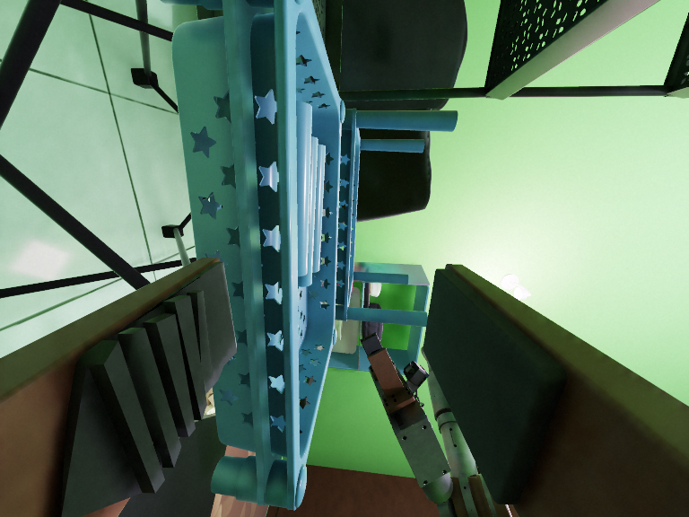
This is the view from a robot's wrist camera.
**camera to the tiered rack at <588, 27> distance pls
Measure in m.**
0.203

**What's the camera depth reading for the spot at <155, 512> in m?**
0.250

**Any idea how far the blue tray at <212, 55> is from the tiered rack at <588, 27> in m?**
0.296

